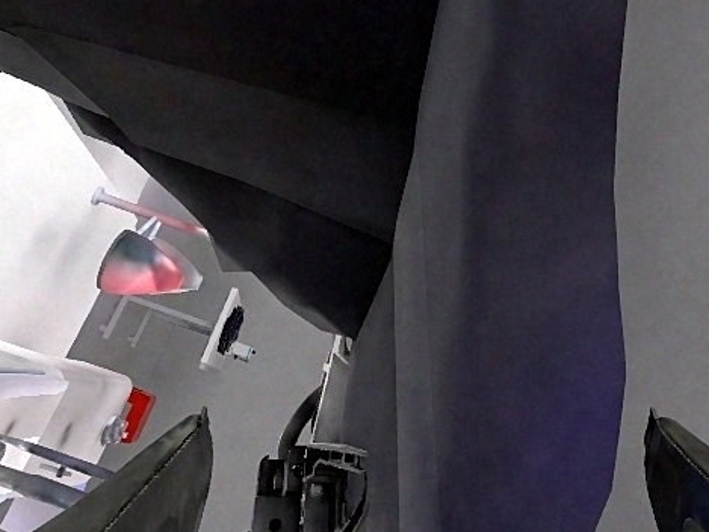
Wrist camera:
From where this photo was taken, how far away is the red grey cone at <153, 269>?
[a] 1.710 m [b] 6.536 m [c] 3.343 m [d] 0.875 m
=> [d]
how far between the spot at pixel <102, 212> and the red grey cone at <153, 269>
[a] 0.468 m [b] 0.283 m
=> [b]
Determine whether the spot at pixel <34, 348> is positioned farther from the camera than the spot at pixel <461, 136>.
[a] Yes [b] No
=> [a]
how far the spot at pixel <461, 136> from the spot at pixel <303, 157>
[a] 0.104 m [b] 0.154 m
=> [a]
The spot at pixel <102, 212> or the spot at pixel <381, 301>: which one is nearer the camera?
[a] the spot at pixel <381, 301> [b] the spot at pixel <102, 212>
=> [a]
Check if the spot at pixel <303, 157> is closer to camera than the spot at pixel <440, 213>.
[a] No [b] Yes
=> [a]
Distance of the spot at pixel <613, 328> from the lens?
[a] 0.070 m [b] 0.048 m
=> [a]
